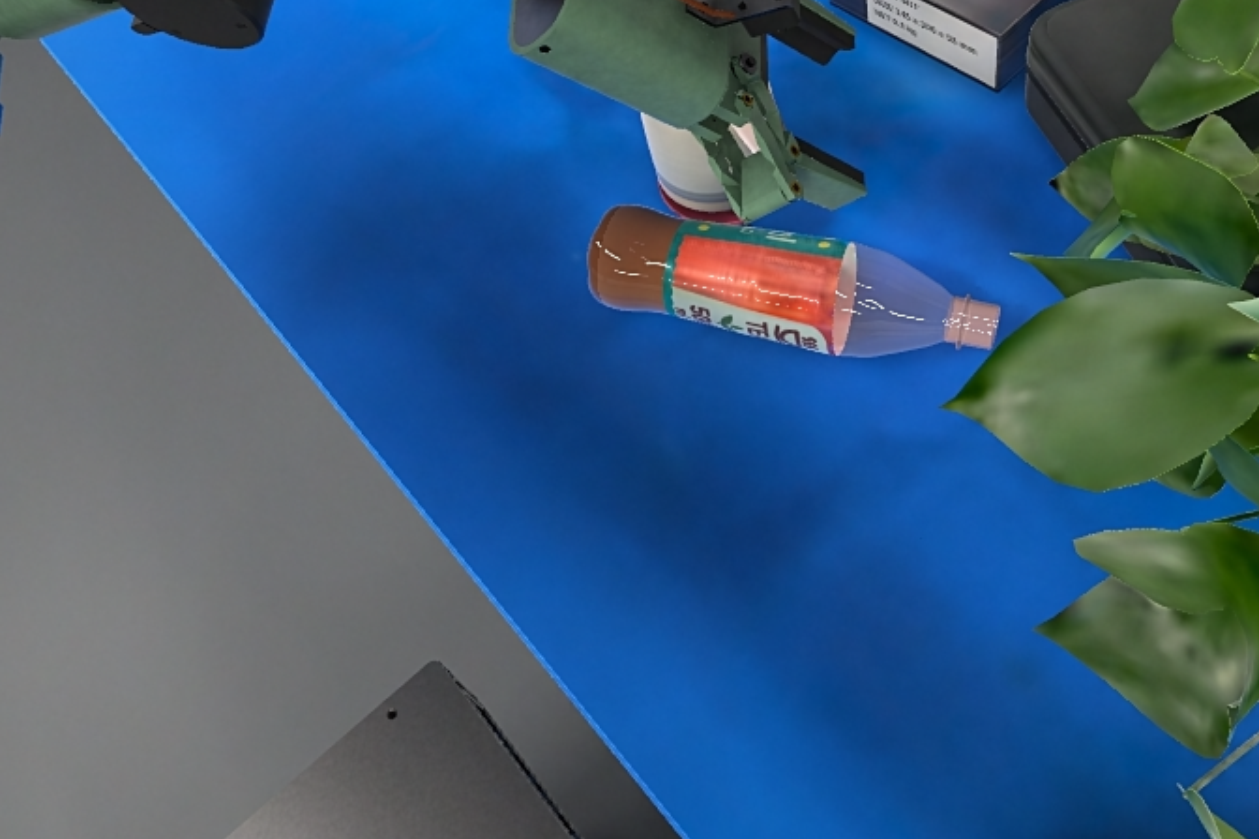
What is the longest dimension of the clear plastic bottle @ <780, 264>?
0.23 m
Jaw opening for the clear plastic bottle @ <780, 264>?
0.06 m
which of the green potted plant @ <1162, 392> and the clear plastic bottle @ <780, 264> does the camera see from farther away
the clear plastic bottle
